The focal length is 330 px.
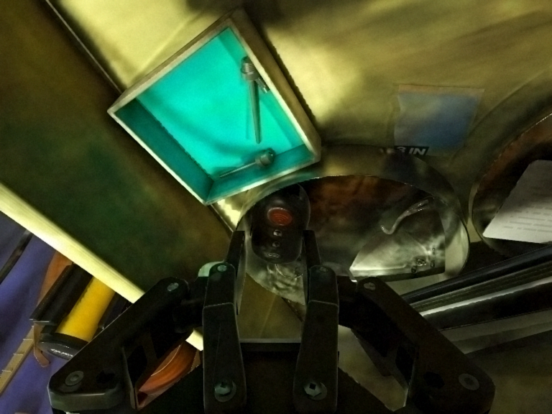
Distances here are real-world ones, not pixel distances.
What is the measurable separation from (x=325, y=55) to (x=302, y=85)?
0.052 ft

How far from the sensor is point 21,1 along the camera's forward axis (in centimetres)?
12.4

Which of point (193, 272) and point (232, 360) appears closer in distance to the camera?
point (232, 360)

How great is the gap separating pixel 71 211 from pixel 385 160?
0.132 metres

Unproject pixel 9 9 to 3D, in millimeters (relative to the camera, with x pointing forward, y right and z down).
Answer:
(120, -96, -71)

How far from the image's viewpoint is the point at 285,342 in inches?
4.39

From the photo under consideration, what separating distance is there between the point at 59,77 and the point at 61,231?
0.062m

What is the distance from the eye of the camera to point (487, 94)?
0.440 feet

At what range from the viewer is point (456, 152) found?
0.156 m

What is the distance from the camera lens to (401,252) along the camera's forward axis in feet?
0.645

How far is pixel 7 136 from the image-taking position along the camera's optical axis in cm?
11.2

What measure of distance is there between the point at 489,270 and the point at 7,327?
1403mm

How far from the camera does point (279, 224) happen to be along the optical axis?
0.588 ft

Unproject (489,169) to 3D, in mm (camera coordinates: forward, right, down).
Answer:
(152, 98, -17)

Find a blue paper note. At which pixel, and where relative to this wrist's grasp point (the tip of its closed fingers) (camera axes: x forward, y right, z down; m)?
(440, 111), offset (-0.049, 0.071, -0.062)

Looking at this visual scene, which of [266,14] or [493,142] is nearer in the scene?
[266,14]

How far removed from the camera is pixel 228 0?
0.406ft

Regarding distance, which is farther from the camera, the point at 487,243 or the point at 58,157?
the point at 487,243
